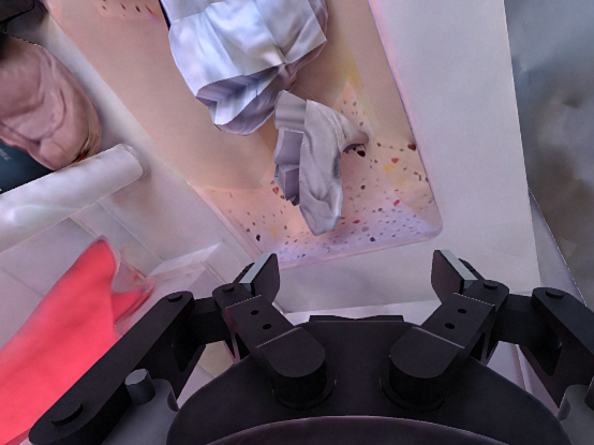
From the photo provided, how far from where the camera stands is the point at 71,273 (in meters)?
0.390

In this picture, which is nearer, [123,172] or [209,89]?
[209,89]

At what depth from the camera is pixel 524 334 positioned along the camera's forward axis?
0.080 meters

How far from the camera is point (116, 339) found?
370mm

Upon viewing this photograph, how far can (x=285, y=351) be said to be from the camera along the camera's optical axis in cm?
6.0

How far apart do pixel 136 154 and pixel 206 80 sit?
0.549 feet

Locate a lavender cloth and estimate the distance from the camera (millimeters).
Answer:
[297, 148], 356 millimeters

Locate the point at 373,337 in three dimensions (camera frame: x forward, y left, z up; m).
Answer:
(0.072, -0.023, -0.034)

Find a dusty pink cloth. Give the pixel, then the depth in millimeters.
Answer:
(63, 125), 363 millimeters

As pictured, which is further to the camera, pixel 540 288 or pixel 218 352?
pixel 218 352

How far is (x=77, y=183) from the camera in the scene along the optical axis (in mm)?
353

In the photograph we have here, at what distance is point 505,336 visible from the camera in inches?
3.28

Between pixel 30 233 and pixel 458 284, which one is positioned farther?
pixel 30 233

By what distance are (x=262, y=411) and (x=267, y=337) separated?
0.018 metres

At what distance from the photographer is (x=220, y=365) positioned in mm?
399

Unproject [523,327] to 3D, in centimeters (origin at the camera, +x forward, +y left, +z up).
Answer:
(8.0, -8.1, -3.7)

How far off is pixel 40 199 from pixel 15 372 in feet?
0.634

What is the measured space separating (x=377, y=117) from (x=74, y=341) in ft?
1.574

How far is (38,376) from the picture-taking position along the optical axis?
0.333 meters
